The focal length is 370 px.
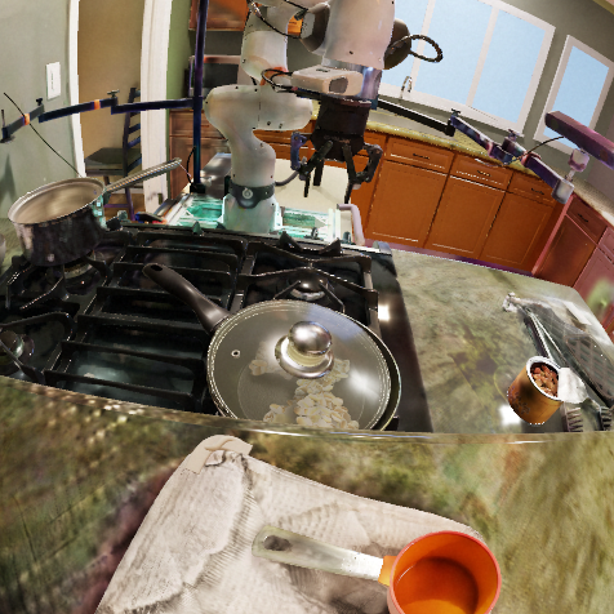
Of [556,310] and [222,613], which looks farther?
[556,310]

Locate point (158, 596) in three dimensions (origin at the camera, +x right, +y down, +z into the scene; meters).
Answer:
(-0.077, 0.141, 0.132)

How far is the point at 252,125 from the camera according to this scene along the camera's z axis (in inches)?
30.62

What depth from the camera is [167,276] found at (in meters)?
0.430

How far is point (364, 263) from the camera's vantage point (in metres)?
0.650

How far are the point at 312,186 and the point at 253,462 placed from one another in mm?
1314

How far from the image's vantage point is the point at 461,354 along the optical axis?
56.4 centimetres

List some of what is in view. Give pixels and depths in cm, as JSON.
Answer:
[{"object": "silver saucepan", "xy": [69, 218], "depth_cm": 48.0}, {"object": "grate", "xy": [8, 289], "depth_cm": 46.2}, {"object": "orange cup", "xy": [443, 566], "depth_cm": 15.5}, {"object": "open brown can", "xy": [541, 376], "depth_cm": 48.6}]

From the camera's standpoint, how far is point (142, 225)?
742 mm

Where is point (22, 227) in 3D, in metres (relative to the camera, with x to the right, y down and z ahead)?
(-0.449, -0.133, 0.454)

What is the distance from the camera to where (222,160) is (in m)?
1.512

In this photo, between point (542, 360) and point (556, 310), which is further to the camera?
point (556, 310)

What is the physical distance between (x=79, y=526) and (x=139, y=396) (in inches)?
10.97

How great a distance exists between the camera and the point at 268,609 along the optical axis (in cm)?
13.7

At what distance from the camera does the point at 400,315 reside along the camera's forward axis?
618mm

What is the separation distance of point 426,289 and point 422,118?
54.5 centimetres

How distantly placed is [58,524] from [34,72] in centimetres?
128.5

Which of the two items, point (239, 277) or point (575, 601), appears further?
point (239, 277)
